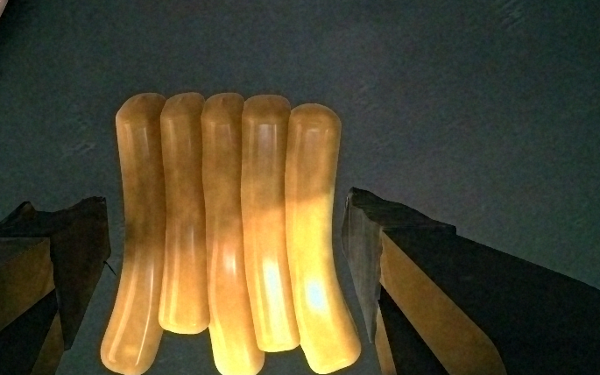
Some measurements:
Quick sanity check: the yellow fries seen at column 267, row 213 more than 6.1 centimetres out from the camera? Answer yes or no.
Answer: Yes.
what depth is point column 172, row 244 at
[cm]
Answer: 13.4 centimetres.
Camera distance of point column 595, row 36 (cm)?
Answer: 20.0 centimetres.
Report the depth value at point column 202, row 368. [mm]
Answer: 240 millimetres.
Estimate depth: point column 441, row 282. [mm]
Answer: 86 millimetres.
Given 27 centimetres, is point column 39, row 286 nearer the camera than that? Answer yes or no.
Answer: Yes.
